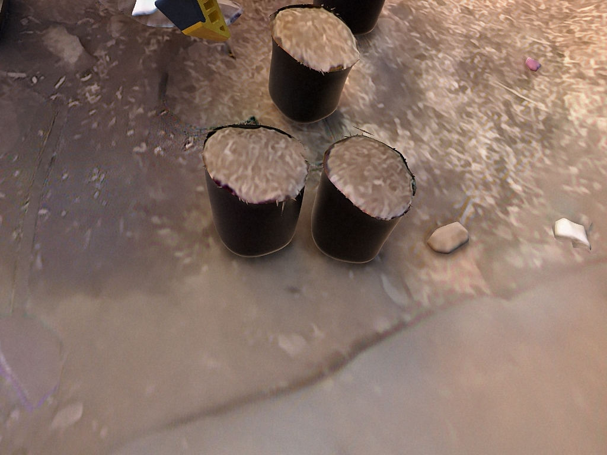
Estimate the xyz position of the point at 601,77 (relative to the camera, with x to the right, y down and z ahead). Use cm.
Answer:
(38.2, -19.2, 82.8)

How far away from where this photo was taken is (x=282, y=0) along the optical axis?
884mm

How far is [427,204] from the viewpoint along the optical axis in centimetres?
73.1

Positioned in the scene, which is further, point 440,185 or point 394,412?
point 440,185

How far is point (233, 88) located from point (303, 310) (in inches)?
12.15

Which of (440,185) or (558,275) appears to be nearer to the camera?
(558,275)

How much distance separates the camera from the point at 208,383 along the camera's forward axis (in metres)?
0.577

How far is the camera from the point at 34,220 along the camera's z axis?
67.2 cm

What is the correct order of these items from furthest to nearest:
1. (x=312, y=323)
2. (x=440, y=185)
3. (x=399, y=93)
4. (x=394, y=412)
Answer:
(x=399, y=93), (x=440, y=185), (x=312, y=323), (x=394, y=412)

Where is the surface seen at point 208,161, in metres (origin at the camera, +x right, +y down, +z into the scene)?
(-0.086, -0.060, 0.591)

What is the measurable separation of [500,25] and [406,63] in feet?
0.530

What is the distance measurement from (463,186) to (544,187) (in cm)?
9.8

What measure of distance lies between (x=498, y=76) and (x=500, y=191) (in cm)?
18.7

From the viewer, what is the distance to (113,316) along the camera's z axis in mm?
617

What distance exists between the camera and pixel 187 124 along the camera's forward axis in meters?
0.763

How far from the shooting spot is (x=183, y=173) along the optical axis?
2.371ft

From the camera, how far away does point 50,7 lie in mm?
830
